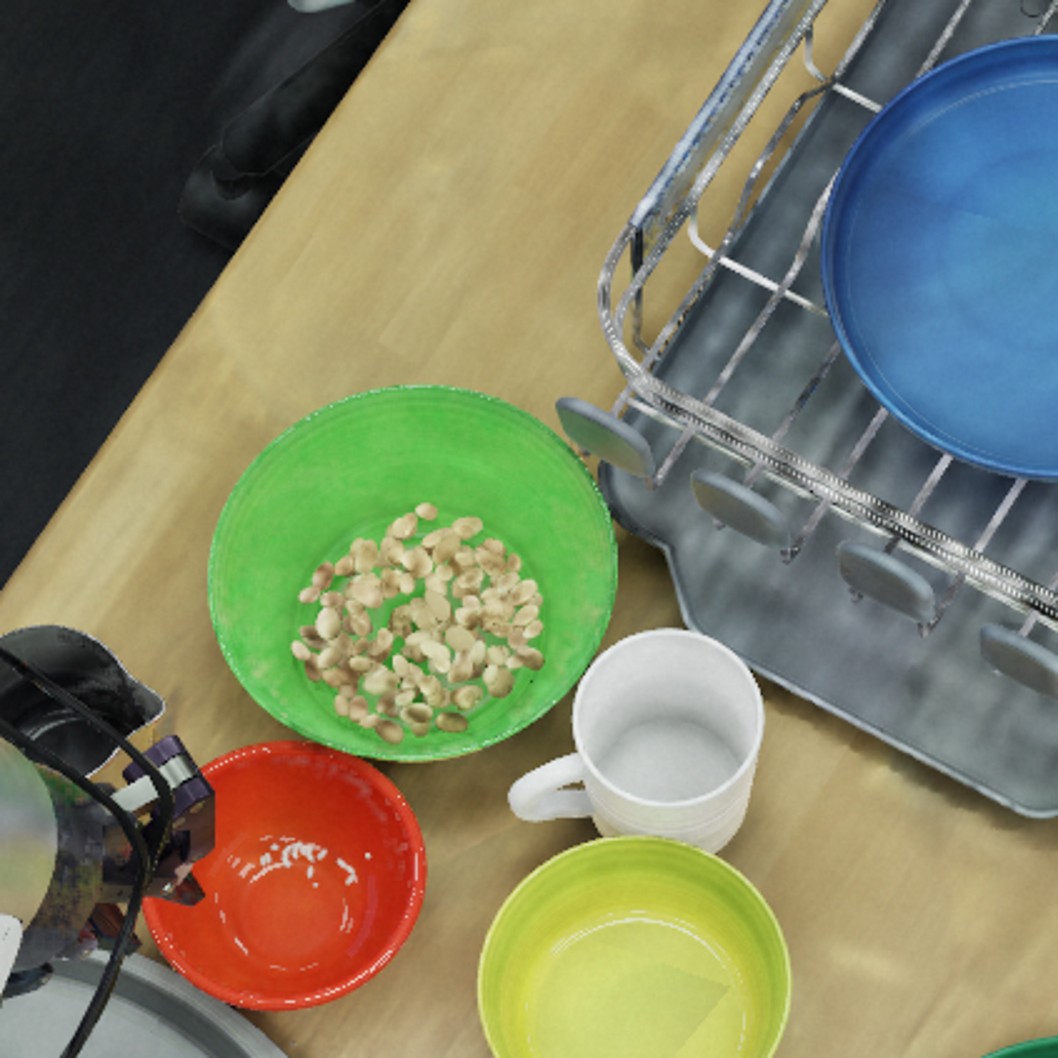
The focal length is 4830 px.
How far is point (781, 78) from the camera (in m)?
2.035
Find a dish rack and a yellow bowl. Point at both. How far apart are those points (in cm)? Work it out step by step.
Dish rack: pixel (719, 131), depth ≈ 192.8 cm
Yellow bowl: pixel (699, 991), depth ≈ 189.0 cm
Offset in the image plane ≈ 34.1 cm
Depth offset = 192.8 - 189.0 = 3.8 cm
Straight-line distance = √(offset in the image plane² + depth offset²) = √(34.1² + 3.8²) = 34.3 cm
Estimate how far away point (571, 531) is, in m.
1.919
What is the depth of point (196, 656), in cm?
194.7
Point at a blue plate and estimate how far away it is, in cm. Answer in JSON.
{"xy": [999, 226], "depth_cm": 191.2}
